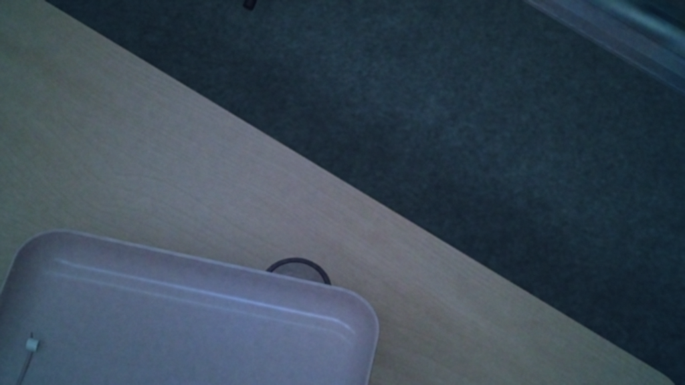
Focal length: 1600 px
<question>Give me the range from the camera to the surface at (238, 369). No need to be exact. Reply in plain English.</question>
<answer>Roughly 36 inches from the viewpoint.</answer>
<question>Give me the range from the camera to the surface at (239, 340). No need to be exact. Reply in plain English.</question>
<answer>Roughly 36 inches from the viewpoint.</answer>
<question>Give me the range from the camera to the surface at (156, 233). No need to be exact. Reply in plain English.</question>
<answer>Roughly 41 inches from the viewpoint.</answer>
